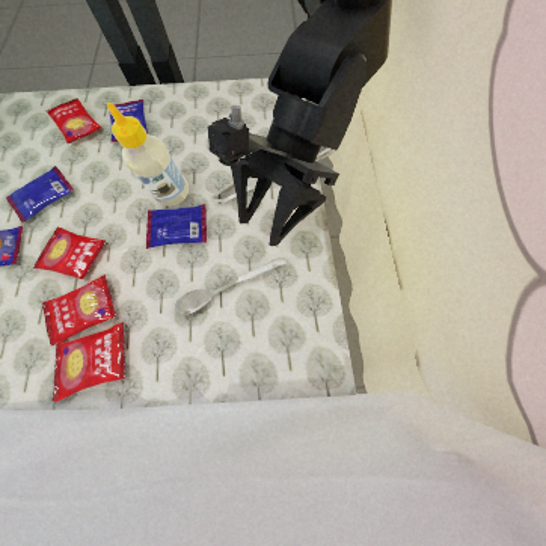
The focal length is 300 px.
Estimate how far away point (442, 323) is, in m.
0.32
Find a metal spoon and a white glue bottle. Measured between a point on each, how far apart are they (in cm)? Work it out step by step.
Metal spoon: pixel (193, 302), depth ≈ 43.9 cm
White glue bottle: pixel (147, 168), depth ≈ 41.2 cm
Difference in the image plane ≈ 19.8 cm
Depth difference = 43.9 - 41.2 = 2.7 cm
Straight-line distance = √(difference in the image plane² + depth difference²) = √(19.8² + 2.7²) = 20.0 cm
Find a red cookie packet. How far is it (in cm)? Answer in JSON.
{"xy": [94, 309], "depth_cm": 42.7}
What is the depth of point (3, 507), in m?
0.17
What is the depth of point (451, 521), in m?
0.12
